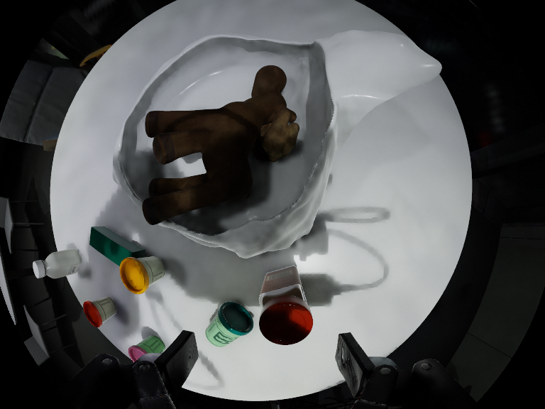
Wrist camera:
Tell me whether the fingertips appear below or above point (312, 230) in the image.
In the image, the fingertips are below point (312, 230).
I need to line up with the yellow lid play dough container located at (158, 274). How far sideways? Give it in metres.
0.155 metres to the left to line up with the yellow lid play dough container located at (158, 274).
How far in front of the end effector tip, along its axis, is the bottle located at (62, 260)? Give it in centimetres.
Estimated 10.4 centimetres.
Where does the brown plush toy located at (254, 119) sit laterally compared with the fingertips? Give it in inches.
From here, 0.6 inches to the left.
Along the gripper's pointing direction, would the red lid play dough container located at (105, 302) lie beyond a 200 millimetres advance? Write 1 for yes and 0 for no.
0
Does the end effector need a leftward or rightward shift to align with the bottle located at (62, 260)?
For the bottle located at (62, 260), it's left.
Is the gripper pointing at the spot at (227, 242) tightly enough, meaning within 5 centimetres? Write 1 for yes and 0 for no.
0
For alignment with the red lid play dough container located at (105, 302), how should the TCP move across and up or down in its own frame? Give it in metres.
The in-plane displacement from the gripper axis to the red lid play dough container located at (105, 302) amounts to 0.297 metres to the left and 0.082 metres down.
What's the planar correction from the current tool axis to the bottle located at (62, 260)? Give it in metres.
In the gripper's own frame, pointing the fingers straight at the bottle located at (62, 260) calls for a shift of 0.398 metres to the left and 0.015 metres down.
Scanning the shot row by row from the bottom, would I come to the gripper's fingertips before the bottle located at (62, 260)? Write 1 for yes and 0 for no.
1.
